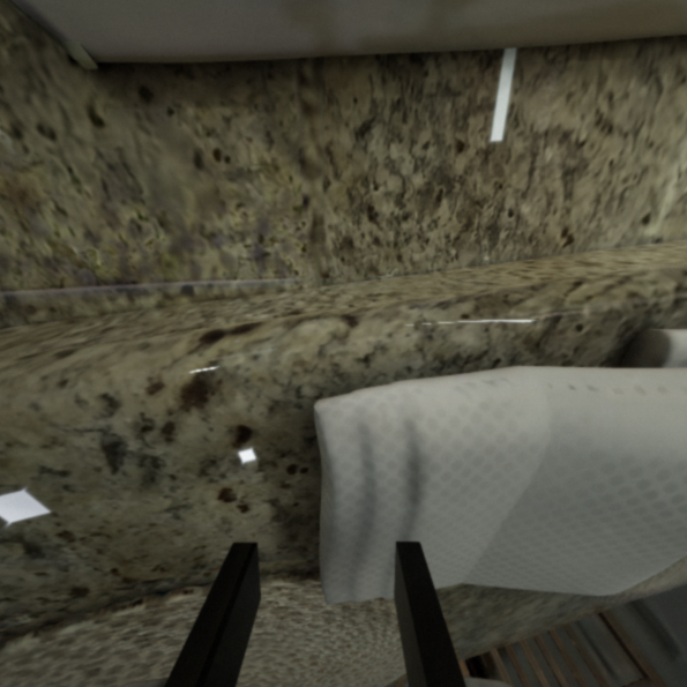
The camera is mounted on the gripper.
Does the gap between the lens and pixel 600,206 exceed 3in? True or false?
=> True.
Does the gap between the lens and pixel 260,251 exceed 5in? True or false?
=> True.
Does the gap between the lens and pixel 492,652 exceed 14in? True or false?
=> True.
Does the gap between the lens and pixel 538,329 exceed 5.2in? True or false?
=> False.
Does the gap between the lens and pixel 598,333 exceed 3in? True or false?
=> True.
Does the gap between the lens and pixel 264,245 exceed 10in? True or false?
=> False.
